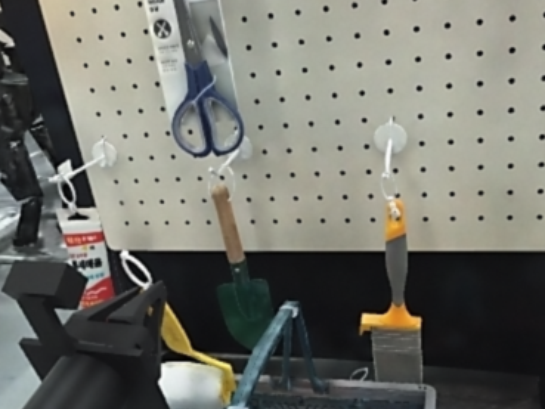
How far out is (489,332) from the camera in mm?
831

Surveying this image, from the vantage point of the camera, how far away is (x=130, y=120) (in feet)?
2.372

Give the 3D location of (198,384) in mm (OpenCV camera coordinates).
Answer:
(-68, 166, 553)

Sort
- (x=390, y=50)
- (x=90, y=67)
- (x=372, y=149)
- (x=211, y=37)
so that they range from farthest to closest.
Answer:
(x=90, y=67) → (x=372, y=149) → (x=390, y=50) → (x=211, y=37)

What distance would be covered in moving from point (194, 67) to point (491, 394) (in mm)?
598

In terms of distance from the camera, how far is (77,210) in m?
0.686

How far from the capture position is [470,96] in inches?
23.78

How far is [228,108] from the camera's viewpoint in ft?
1.917

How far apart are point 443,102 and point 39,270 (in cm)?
42.2

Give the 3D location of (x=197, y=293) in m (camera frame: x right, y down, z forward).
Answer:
(-0.119, 0.140, 0.949)

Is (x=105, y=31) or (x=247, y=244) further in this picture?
(x=247, y=244)

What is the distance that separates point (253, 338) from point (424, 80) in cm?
34.8

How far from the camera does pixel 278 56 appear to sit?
0.642 m

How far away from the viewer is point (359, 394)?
2.167ft

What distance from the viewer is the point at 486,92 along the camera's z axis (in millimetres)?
598

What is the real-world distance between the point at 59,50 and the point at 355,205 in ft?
1.275

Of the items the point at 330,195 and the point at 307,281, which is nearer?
the point at 330,195
